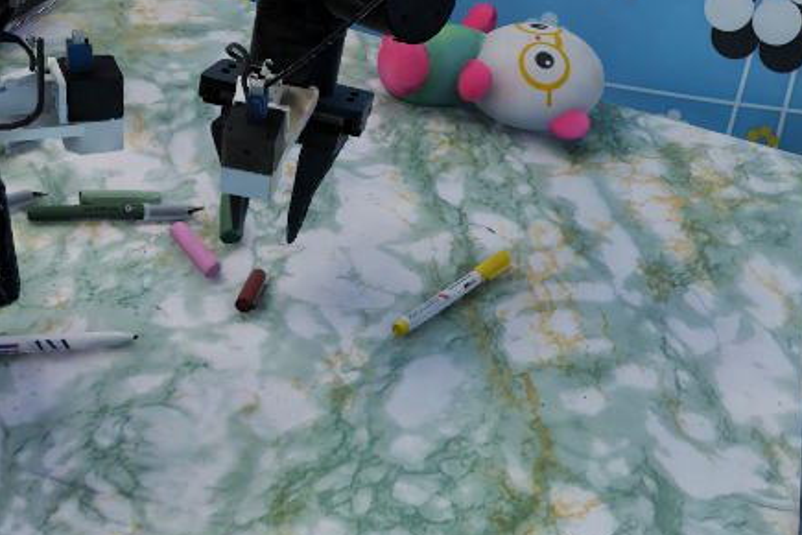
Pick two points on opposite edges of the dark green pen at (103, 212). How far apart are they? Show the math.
True size ≈ 12.0 cm
Edge pixels: (26, 214), (199, 210)
Size in pixels = √((199 - 26)² + (214 - 210)²) = 173 px
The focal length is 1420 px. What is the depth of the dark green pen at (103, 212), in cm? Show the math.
Distance = focal length · true size / size in pixels = 1420 · 12.0 / 173 = 98.5 cm
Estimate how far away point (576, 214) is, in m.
1.14
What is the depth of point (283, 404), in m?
0.85
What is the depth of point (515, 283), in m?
1.03
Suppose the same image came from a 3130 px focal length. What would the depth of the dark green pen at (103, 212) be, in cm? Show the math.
Distance = focal length · true size / size in pixels = 3130 · 12.0 / 173 = 217.1 cm
